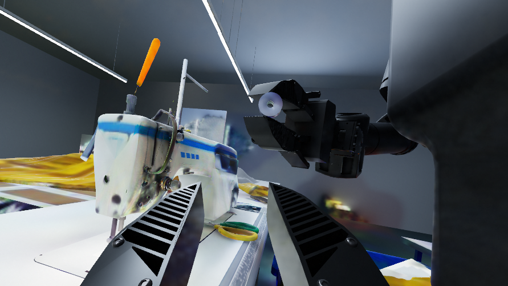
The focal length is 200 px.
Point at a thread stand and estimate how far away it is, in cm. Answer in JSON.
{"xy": [179, 101], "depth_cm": 92.9}
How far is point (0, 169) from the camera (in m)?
0.77
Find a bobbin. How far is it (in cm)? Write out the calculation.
Pixel: (262, 108)
Opposite edges: (258, 101), (282, 107)
Size in the image = √((282 - 258)² + (107 - 101)²) = 25 px
True size ≈ 2.1 cm
Depth = focal length · true size / size in the image = 200 · 2.1 / 25 = 16.8 cm
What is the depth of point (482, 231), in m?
0.13
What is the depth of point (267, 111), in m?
0.17
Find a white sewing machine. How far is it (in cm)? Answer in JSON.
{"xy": [127, 141], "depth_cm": 29.2}
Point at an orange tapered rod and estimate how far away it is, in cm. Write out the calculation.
Pixel: (150, 53)
Opposite edges: (139, 86), (157, 38)
Size in the image = √((157 - 139)² + (86 - 38)²) = 51 px
True size ≈ 7.9 cm
Depth = focal length · true size / size in the image = 200 · 7.9 / 51 = 31.0 cm
